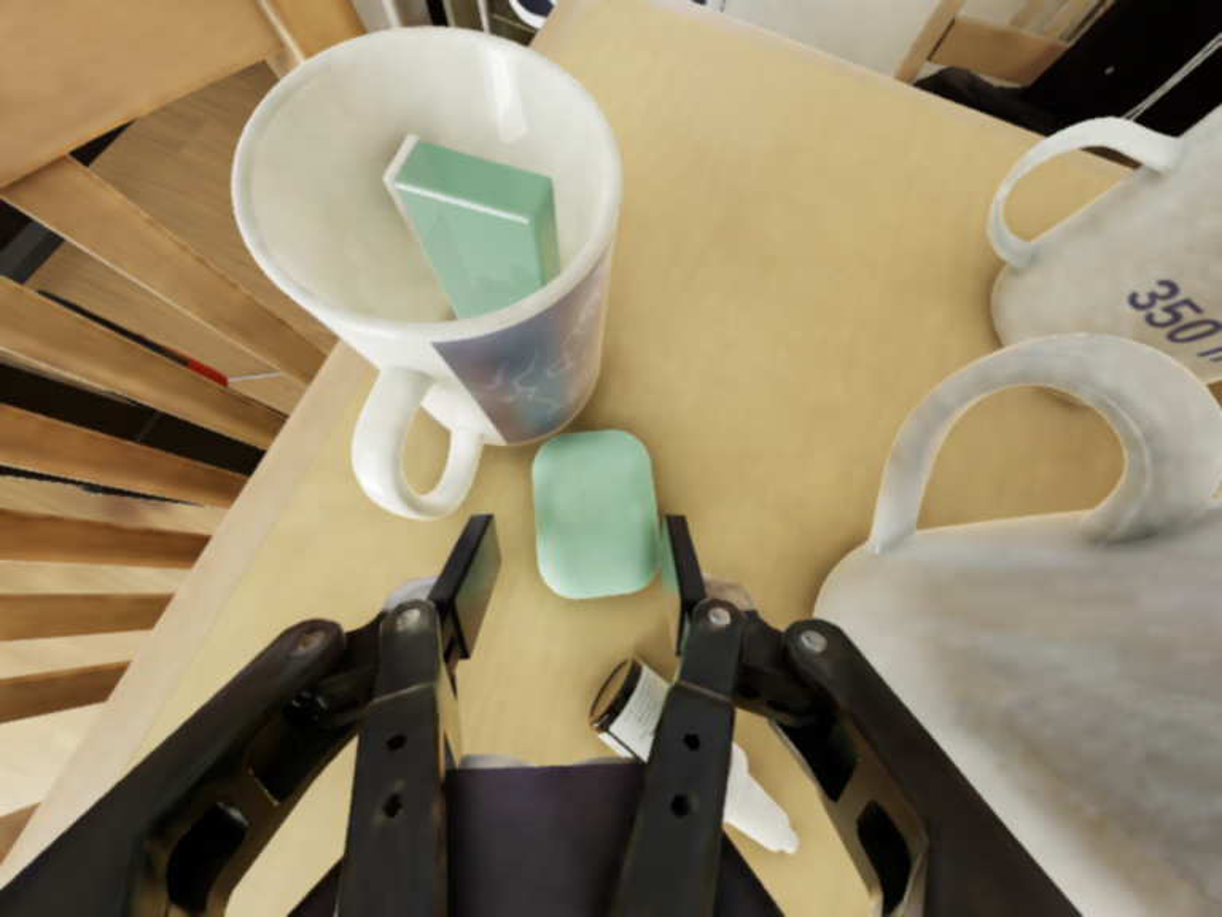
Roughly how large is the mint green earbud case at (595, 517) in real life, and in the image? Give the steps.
True span ≈ 5.7 cm
Opposite edges: (588, 431), (603, 595)
Apparent span = sqrt((603 - 588)^2 + (595 - 431)^2) = 165 px
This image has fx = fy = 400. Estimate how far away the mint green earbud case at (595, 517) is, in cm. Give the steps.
Distance from the camera = focal length * true span / apparent span = 400 * 5.7 / 165 = 13.8 cm
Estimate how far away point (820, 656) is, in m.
0.081
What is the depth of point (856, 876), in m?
0.139
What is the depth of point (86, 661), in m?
0.801
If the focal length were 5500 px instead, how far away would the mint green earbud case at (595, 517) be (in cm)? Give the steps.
Distance from the camera = focal length * true span / apparent span = 5500 * 5.7 / 165 = 190.0 cm
